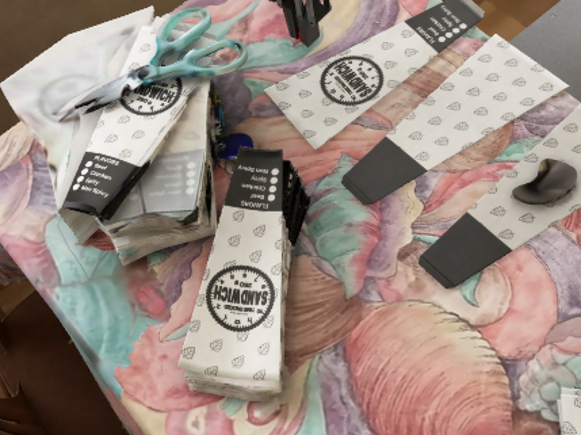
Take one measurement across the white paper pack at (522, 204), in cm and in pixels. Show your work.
Real size: about 8.0 cm
Endpoints: (499, 180), (545, 228)
Size in the image = sqrt((545 - 499)^2 + (228 - 180)^2) = 66 px
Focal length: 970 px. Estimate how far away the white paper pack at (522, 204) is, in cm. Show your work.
Distance = focal length * real size / size in the image = 970 * 8.0 / 66 = 117.6 cm
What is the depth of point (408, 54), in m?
1.262
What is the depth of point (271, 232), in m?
1.136
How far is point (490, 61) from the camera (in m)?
1.232
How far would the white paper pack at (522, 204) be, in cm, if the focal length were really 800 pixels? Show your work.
Distance = focal length * real size / size in the image = 800 * 8.0 / 66 = 97.0 cm
